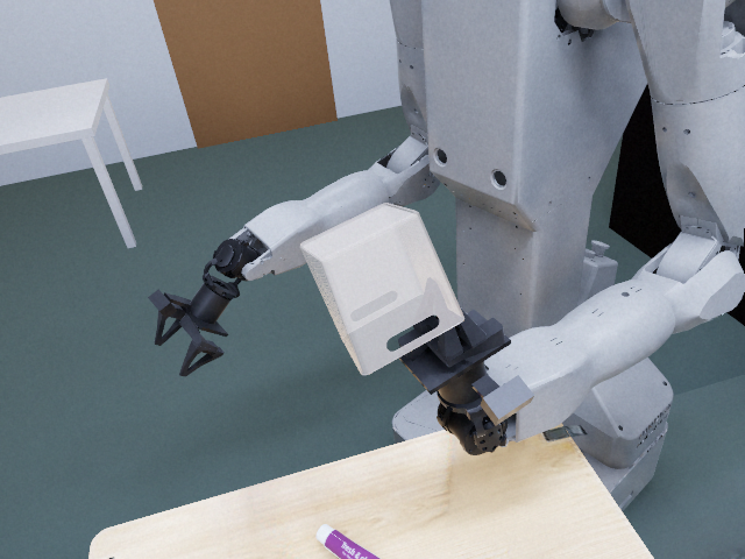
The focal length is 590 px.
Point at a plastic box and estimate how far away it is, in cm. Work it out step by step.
Pixel: (387, 253)
Edge pixels: (352, 217), (414, 349)
Size in the image = sqrt((414 - 352)^2 + (349 - 217)^2) = 146 px
Actual size: about 13.9 cm
Depth = focal length * actual size / size in the image = 590 * 13.9 / 146 = 56.2 cm
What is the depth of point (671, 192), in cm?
82.7
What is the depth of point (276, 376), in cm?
203.1
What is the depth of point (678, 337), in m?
1.987
